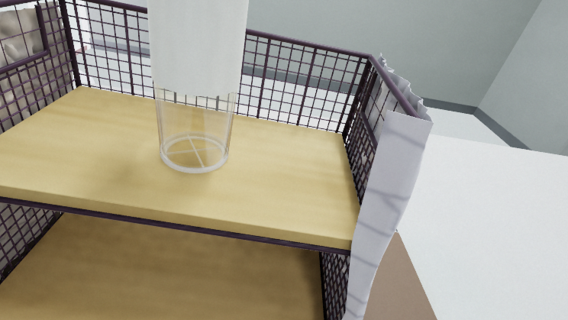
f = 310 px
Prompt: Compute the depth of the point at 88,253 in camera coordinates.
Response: 0.303 metres

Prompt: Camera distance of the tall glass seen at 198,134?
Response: 0.221 metres

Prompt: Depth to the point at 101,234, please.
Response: 0.323 metres

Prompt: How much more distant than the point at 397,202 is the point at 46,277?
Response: 0.081 metres

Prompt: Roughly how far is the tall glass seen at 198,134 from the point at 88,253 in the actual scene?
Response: 0.190 metres

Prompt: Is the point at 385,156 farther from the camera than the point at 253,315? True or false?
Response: False

